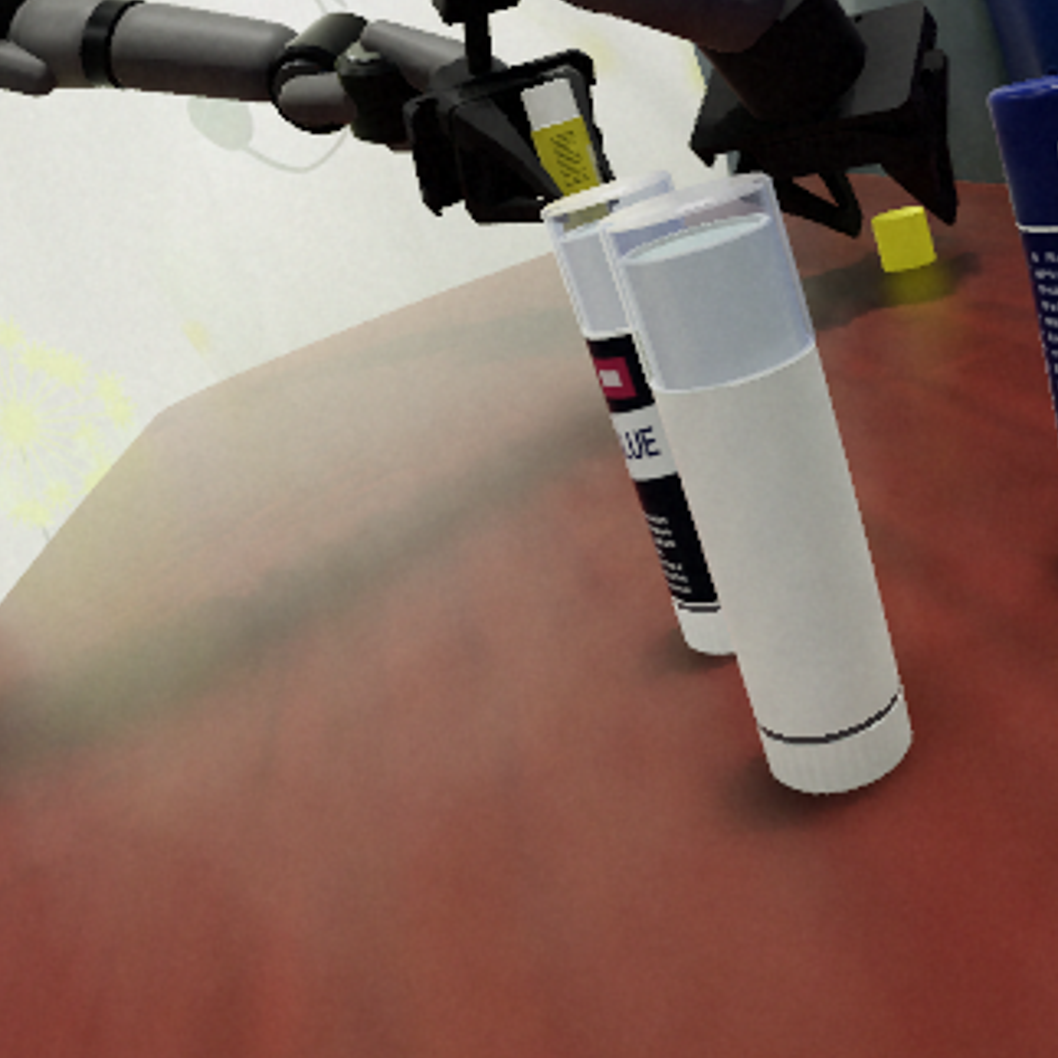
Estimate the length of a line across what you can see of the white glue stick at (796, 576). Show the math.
Physical size ≈ 2.4 cm
Opposite edges: (720, 600), (870, 554)
Size in pixels = √((870 − 720)² + (600 − 554)²) = 157 px
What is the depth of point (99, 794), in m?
0.269
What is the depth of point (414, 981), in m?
0.172
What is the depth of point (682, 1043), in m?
0.145
